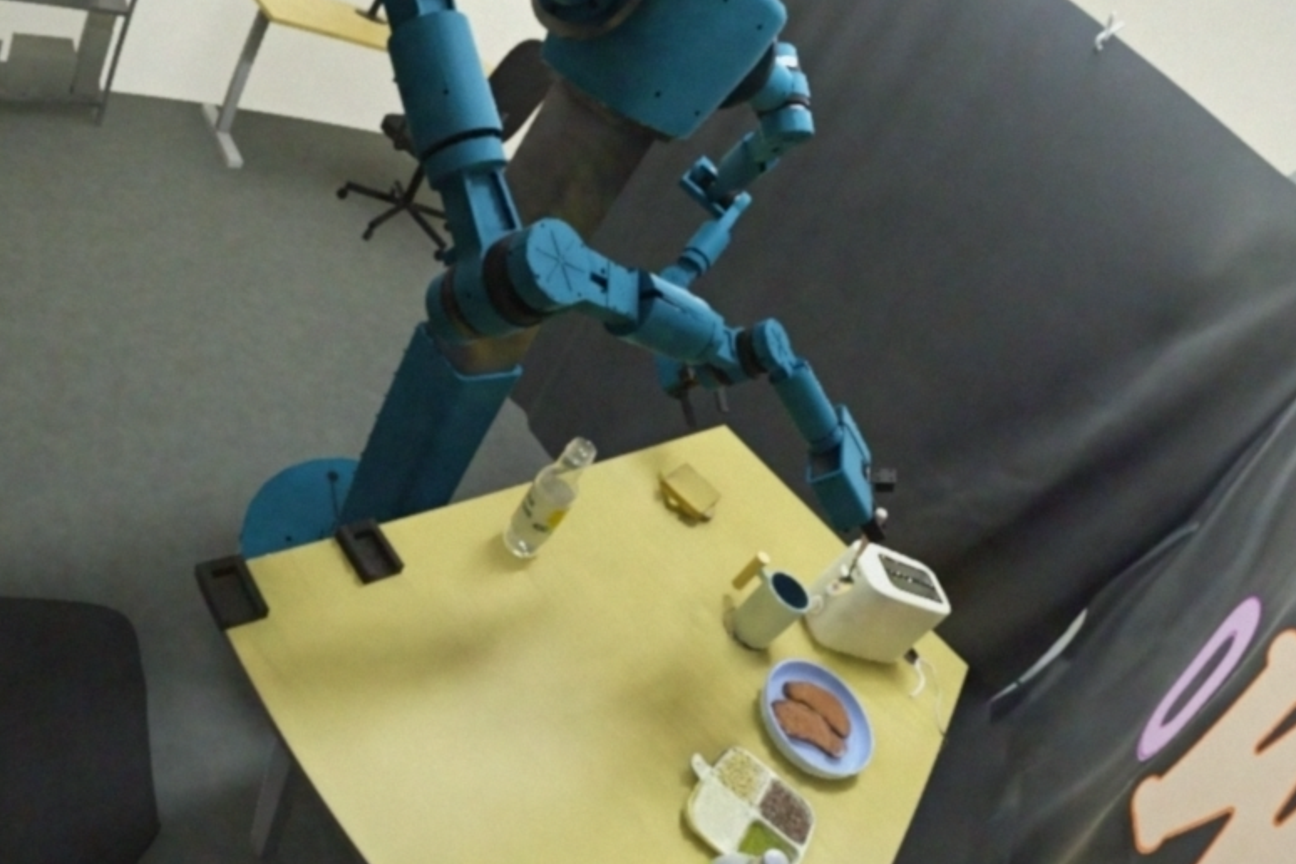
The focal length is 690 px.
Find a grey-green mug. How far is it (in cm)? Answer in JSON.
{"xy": [772, 606], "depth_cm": 99.2}
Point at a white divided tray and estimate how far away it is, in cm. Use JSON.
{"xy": [719, 807], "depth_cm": 71.9}
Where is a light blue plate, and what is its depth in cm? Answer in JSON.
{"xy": [863, 754], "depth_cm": 93.0}
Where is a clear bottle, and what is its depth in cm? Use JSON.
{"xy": [524, 541], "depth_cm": 88.7}
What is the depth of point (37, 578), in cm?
90.4
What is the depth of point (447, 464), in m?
1.116
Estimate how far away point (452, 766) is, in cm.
60.0
